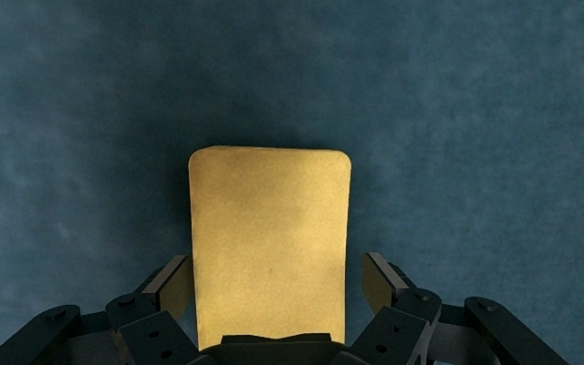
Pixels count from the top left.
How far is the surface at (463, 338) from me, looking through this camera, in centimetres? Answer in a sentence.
The camera is separated from the surface at (463, 338) by 8.9 cm.
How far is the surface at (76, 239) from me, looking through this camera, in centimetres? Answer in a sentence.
The camera is separated from the surface at (76, 239) by 15.6 cm.
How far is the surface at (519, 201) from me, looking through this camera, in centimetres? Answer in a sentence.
The camera is separated from the surface at (519, 201) by 16.7 cm.
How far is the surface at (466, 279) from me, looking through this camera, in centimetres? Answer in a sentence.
The camera is separated from the surface at (466, 279) by 17.4 cm.
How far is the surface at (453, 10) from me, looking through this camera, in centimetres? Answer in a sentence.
The camera is separated from the surface at (453, 10) by 14.6 cm.
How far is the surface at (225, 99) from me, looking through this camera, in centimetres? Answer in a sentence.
The camera is separated from the surface at (225, 99) by 14.8 cm.
